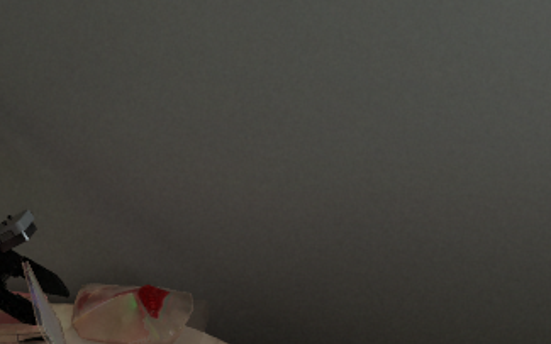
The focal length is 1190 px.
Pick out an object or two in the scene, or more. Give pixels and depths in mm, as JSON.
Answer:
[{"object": "clear plastic bag", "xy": [158, 314], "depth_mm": 1541}]

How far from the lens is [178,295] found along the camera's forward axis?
1.59 m

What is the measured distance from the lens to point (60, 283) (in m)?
1.53

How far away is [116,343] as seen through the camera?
1542 mm

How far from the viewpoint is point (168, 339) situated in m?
1.54

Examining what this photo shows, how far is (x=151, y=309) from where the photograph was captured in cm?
154.6
